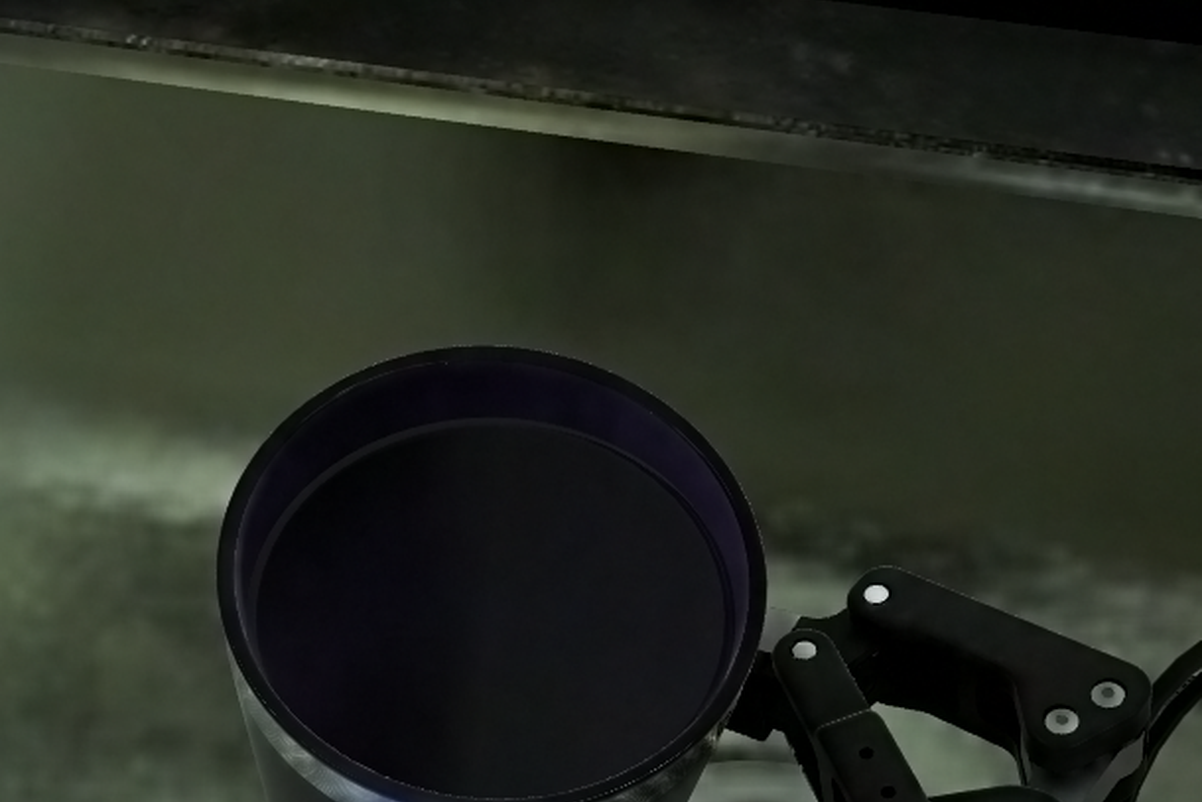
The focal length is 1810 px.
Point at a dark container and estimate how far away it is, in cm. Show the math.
Pixel: (499, 761)
Opposite edges: (254, 755), (764, 628)
Apparent span = √((764 - 254)² + (755 - 628)²) = 526 px
Real span ≈ 8.2 cm
Depth = focal length · real span / apparent span = 1810 · 8.2 / 526 = 28.2 cm
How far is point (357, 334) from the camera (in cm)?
43.9
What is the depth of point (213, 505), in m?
0.479
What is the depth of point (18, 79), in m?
0.388
